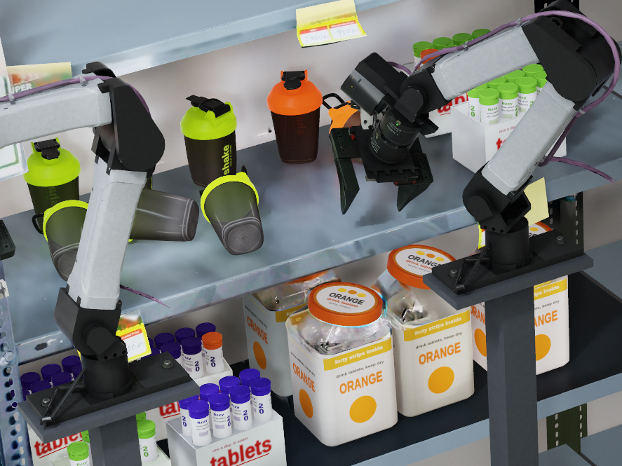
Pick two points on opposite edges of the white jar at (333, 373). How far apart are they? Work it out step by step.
True span ≈ 16.7 cm
Opposite edges: (291, 378), (394, 368)
Apparent span = √((394 − 291)² + (378 − 368)²) = 103 px
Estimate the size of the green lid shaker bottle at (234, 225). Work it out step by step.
True span ≈ 11.5 cm
Opposite edges: (224, 182), (242, 254)
Apparent span = √((242 − 224)² + (254 − 182)²) = 74 px
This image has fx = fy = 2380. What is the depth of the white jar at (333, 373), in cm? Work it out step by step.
Depth = focal length × true span / apparent span = 2380 × 16.7 / 103 = 385.9 cm
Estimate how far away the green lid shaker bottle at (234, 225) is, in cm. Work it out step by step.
Depth = focal length × true span / apparent span = 2380 × 11.5 / 74 = 369.9 cm
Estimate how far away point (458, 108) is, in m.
3.68
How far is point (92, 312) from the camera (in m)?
3.09
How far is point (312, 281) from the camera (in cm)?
381.3
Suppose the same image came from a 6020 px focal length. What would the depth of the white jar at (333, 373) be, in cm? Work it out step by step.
Depth = focal length × true span / apparent span = 6020 × 16.7 / 103 = 976.1 cm
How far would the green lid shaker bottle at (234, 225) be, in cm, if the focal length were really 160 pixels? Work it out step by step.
Depth = focal length × true span / apparent span = 160 × 11.5 / 74 = 24.9 cm
